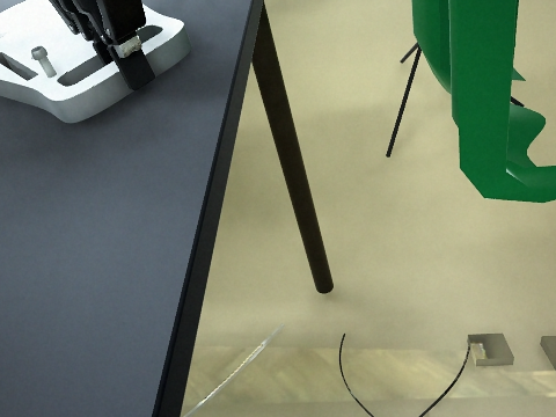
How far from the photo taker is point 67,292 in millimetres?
276

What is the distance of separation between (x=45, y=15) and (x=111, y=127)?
23.6cm

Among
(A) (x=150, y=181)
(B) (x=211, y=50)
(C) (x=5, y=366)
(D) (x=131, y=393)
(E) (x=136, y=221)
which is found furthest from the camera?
(B) (x=211, y=50)

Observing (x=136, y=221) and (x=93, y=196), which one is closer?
(x=136, y=221)

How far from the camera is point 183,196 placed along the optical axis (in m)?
0.311

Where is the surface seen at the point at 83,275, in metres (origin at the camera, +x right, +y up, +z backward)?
(-0.105, -0.036, -0.283)

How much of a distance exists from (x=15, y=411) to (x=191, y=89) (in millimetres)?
252

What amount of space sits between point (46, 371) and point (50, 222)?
109mm

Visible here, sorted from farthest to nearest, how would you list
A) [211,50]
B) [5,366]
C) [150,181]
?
[211,50] > [150,181] > [5,366]

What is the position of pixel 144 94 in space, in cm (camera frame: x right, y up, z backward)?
(-10.6, 8.9, -41.3)

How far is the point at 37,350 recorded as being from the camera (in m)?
0.253

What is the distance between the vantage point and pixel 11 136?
1.361ft

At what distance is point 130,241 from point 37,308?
59 millimetres

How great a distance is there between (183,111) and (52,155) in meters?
0.100

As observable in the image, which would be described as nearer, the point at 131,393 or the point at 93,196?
the point at 131,393

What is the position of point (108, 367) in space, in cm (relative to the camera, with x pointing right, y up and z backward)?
(-7.7, -7.2, -23.6)

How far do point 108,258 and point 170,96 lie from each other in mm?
159

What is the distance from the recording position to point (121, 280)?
0.897 ft

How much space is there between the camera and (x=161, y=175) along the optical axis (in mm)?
331

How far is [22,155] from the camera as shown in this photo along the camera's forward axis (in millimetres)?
388

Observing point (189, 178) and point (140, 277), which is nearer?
point (140, 277)

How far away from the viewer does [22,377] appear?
0.243 metres

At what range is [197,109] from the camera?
1.240 ft
